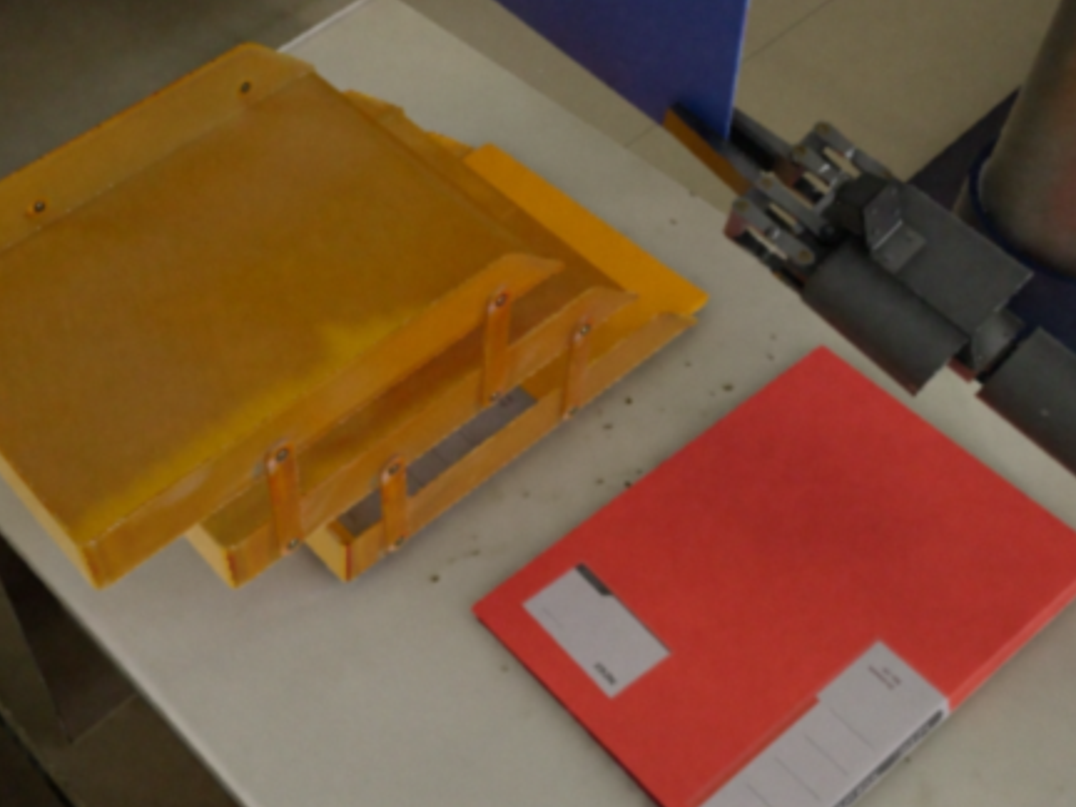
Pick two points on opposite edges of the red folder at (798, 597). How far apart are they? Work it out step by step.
Real span ≈ 24.5 cm
Opposite edges: (669, 458), (926, 735)
Apparent span = sqrt((926 - 669)^2 + (735 - 458)^2) = 378 px
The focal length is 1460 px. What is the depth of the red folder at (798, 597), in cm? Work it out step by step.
Depth = focal length * real span / apparent span = 1460 * 24.5 / 378 = 94.6 cm
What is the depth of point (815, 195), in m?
0.827
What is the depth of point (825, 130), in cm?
81.3
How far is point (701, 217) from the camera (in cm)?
118.2
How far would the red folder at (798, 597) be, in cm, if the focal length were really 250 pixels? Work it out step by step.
Depth = focal length * real span / apparent span = 250 * 24.5 / 378 = 16.2 cm
